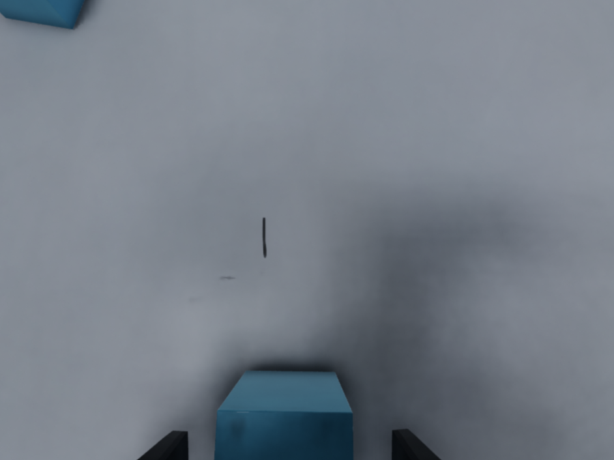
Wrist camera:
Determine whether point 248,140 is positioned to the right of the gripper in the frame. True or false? false
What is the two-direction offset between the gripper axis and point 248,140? 24 millimeters to the left, then 125 millimeters up
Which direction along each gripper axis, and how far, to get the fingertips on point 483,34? 105 millimeters to the right, then 188 millimeters up, then 63 millimeters forward
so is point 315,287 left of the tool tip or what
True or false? false
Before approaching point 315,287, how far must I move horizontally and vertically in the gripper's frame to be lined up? 10 millimeters to the right, then 51 millimeters up
